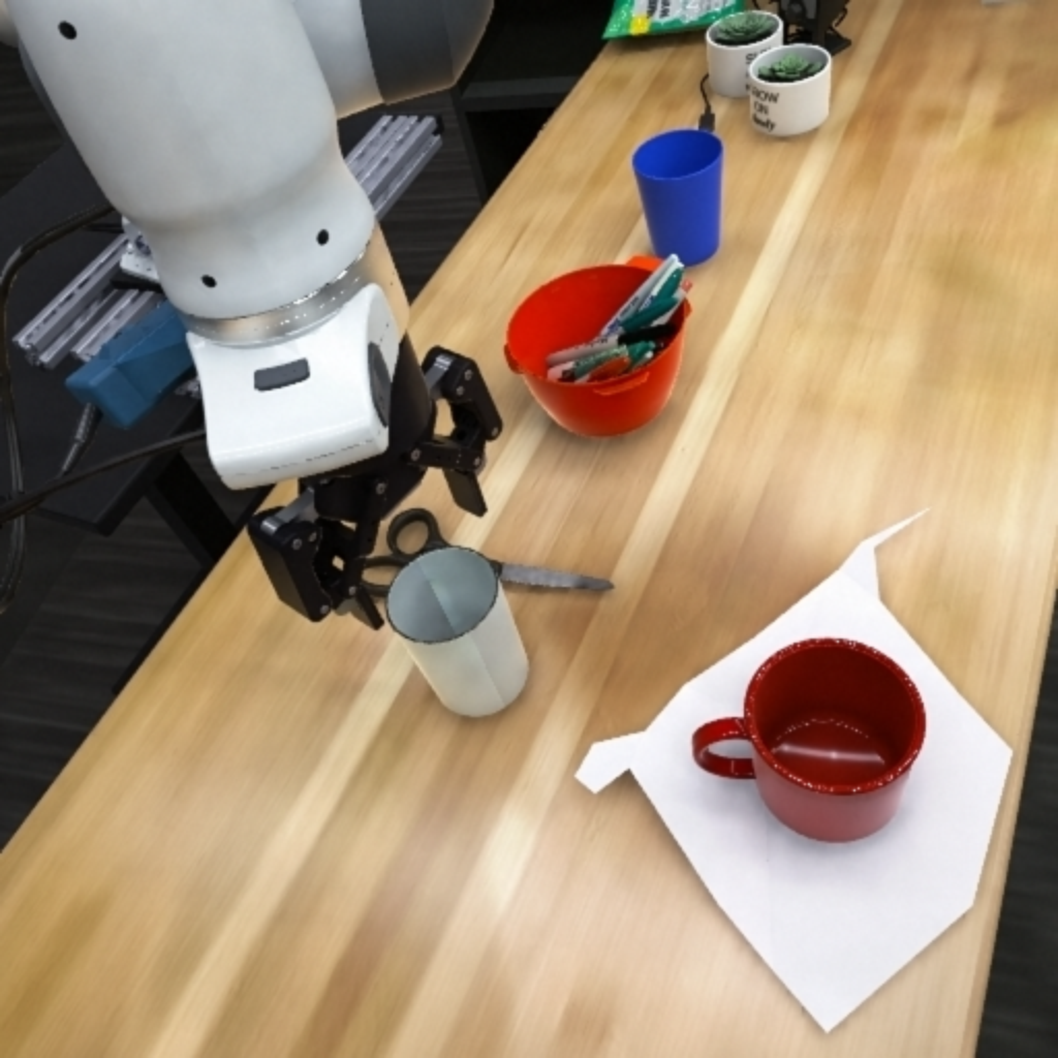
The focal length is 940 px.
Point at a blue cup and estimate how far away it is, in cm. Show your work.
Location: (672, 160)
Edges: (640, 197), (721, 197)
Apparent size = 721 - 640 = 81 px
True size ~ 6.9 cm
Distance from the camera = focal length * true size / apparent size = 940 * 6.9 / 81 = 80.1 cm
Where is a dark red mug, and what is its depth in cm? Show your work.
Location: (860, 732)
Edges: (769, 809), (878, 651)
Apparent size = sqrt((878 - 769)**2 + (809 - 651)**2) = 192 px
True size ~ 10.5 cm
Distance from the camera = focal length * true size / apparent size = 940 * 10.5 / 192 = 51.4 cm
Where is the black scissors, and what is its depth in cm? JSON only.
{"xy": [375, 561], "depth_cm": 70.5}
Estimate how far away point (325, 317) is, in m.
0.355
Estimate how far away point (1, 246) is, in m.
1.351
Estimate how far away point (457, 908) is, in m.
0.541
